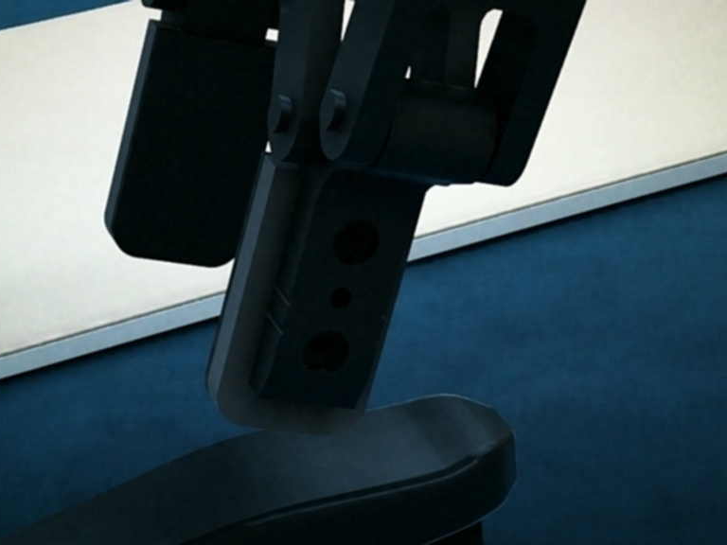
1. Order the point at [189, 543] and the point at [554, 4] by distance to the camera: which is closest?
the point at [554, 4]
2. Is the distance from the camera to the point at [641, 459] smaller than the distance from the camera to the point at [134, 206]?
no
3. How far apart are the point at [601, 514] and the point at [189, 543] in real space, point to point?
11.9 cm
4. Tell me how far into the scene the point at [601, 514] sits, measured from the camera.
46.2 cm
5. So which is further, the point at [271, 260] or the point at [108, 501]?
the point at [108, 501]
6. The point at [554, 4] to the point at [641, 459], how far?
19.6 cm
